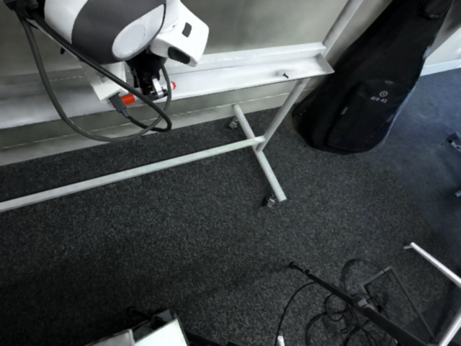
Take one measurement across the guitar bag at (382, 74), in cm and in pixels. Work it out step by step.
Real size ≈ 36.1 cm
Opposite edges: (349, 46), (409, 97)
Size in the image = √((409 - 349)² + (97 - 46)²) = 79 px
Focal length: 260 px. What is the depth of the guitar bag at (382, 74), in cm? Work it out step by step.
Distance from the camera = focal length × real size / size in the image = 260 × 36.1 / 79 = 118.8 cm
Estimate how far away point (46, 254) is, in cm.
94.6
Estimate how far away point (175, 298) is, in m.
0.982
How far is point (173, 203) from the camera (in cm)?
113.9
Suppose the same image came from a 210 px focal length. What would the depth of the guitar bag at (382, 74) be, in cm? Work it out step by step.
Distance from the camera = focal length × real size / size in the image = 210 × 36.1 / 79 = 96.0 cm
